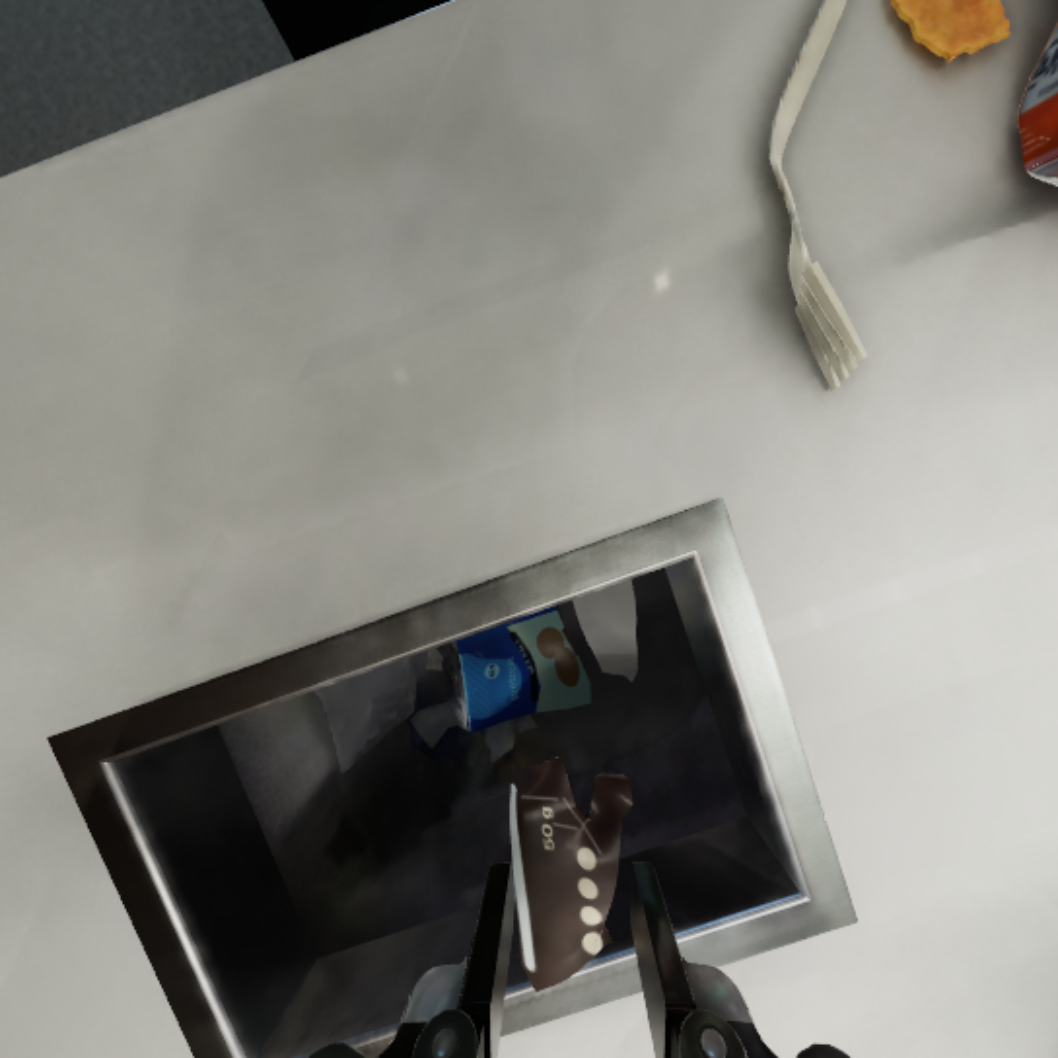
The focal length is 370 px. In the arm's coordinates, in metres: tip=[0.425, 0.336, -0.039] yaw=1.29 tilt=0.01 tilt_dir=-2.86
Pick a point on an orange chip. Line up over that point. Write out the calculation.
Orange chip: pixel (957, 12)
Going straight down, the gripper lands at: (569, 856)
Offset right in the picture ~ 0.135 m
Offset up in the picture ~ 0.293 m
Picture right, in the arm's axes = (cos(yaw), sin(yaw)) = (cos(1.29), sin(1.29)) = (0.277, 0.961)
Picture up, in the arm's axes = (-sin(yaw), cos(yaw)) = (-0.961, 0.277)
Move = offset right * picture right + offset up * picture up = 0.135 * (0.277, 0.961) + 0.293 * (-0.961, 0.277) = (-0.244, 0.211) m
Target = tip + move = (0.425, 0.336) + (-0.244, 0.211) = (0.181, 0.547) m
Distance to move = sqrt((-0.244)**2 + 0.211**2) = 0.323 m
Lined up before moving (within 0.02 m)? 0.323 >= 0.02, so no
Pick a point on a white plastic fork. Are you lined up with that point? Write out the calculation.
White plastic fork: pixel (837, 349)
Going straight down, the gripper lands at: (569, 856)
Offset right in the picture ~ 0.091 m
Offset up in the picture ~ 0.173 m
Picture right, in the arm's axes = (cos(yaw), sin(yaw)) = (cos(1.29), sin(1.29)) = (0.277, 0.961)
Picture up, in the arm's axes = (-sin(yaw), cos(yaw)) = (-0.961, 0.277)
Move = offset right * picture right + offset up * picture up = 0.091 * (0.277, 0.961) + 0.173 * (-0.961, 0.277) = (-0.141, 0.135) m
Target = tip + move = (0.425, 0.336) + (-0.141, 0.135) = (0.284, 0.471) m
Distance to move = sqrt((-0.141)**2 + 0.135**2) = 0.195 m
Lined up (within 0.02 m)? 0.195 >= 0.02, so no
